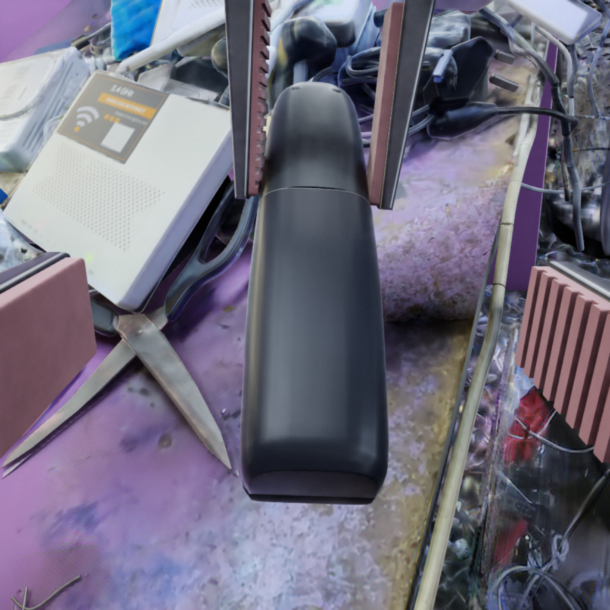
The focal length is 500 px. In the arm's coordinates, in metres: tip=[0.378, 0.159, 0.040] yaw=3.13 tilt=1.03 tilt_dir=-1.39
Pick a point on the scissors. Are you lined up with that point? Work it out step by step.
Scissors: at (132, 330)
Spot straight below the gripper: (319, 316)
Gap right in the image ≈ -0.157 m
Gap up in the image ≈ 0.111 m, ignoring height (the point only appears below the landing spot because of the viewpoint)
Image right, in the arm's axes = (cos(yaw), sin(yaw)) = (cos(3.13), sin(3.13)) = (-1.000, 0.012)
Image up, in the arm's axes = (-sin(yaw), cos(yaw)) = (-0.012, -1.000)
Move = gap right * image right + gap up * image up = -0.157 * (-1.000, 0.012) + 0.111 * (-0.012, -1.000) = (0.156, -0.113) m
Target = tip + move = (0.378, 0.159) + (0.156, -0.113) = (0.534, 0.046) m
Length of the move = sqrt(0.156^2 + (-0.113)^2) = 0.193 m
Lined up (within 0.02 m)? 0.193 >= 0.02, so no
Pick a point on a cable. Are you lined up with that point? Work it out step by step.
Cable: at (554, 89)
Spot straight below the gripper: (319, 316)
Gap right in the image ≈ 0.138 m
Gap up in the image ≈ 0.279 m
Image right, in the arm's axes = (cos(yaw), sin(yaw)) = (cos(3.13), sin(3.13)) = (-1.000, 0.012)
Image up, in the arm's axes = (-sin(yaw), cos(yaw)) = (-0.012, -1.000)
Move = gap right * image right + gap up * image up = 0.138 * (-1.000, 0.012) + 0.279 * (-0.012, -1.000) = (-0.141, -0.277) m
Target = tip + move = (0.378, 0.159) + (-0.141, -0.277) = (0.237, -0.118) m
Length of the move = sqrt((-0.141)^2 + (-0.277)^2) = 0.311 m
Lined up (within 0.02 m)? 0.311 >= 0.02, so no
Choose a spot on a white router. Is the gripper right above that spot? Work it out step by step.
White router: at (93, 182)
Spot straight below the gripper: (319, 316)
Gap right in the image ≈ -0.184 m
Gap up in the image ≈ 0.210 m
Image right, in the arm's axes = (cos(yaw), sin(yaw)) = (cos(3.13), sin(3.13)) = (-1.000, 0.012)
Image up, in the arm's axes = (-sin(yaw), cos(yaw)) = (-0.012, -1.000)
Move = gap right * image right + gap up * image up = -0.184 * (-1.000, 0.012) + 0.210 * (-0.012, -1.000) = (0.181, -0.212) m
Target = tip + move = (0.378, 0.159) + (0.181, -0.212) = (0.559, -0.053) m
Length of the move = sqrt(0.181^2 + (-0.212)^2) = 0.279 m
Lined up (within 0.02 m)? 0.279 >= 0.02, so no
